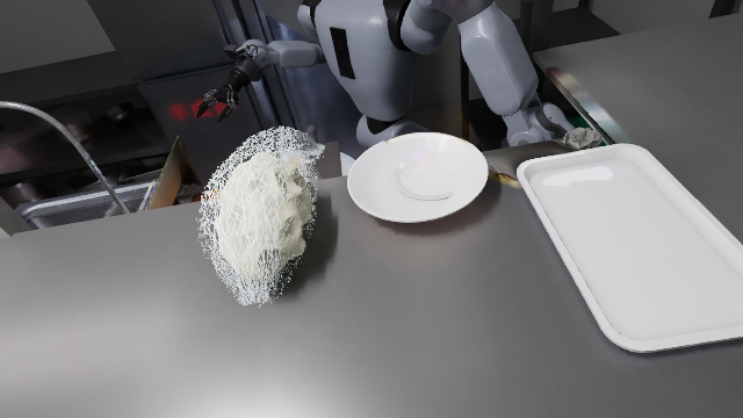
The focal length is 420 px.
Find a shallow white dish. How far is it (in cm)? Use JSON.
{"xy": [467, 167], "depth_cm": 60.8}
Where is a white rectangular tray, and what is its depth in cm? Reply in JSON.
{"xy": [661, 236], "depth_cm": 49.1}
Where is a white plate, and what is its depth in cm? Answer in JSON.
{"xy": [396, 174], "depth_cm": 64.0}
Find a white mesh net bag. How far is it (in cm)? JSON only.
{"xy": [249, 238], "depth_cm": 45.5}
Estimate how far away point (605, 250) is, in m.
0.489
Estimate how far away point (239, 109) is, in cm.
212.3
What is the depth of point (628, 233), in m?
0.501
